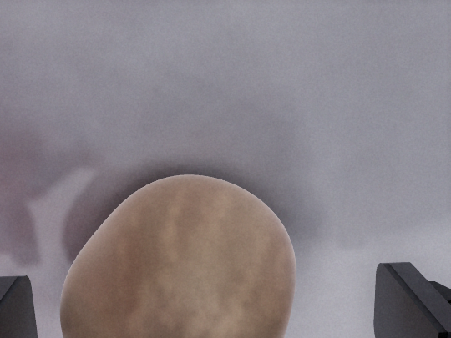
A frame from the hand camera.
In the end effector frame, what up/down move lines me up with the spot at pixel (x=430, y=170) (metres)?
Up 0.03m.

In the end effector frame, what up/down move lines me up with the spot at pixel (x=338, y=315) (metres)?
Down 0.02m.

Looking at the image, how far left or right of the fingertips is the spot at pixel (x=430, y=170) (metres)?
Right 0.06m.

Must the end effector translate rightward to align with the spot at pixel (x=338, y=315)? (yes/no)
Yes.

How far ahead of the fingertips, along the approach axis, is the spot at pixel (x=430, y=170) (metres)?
Roughly 0.01m.

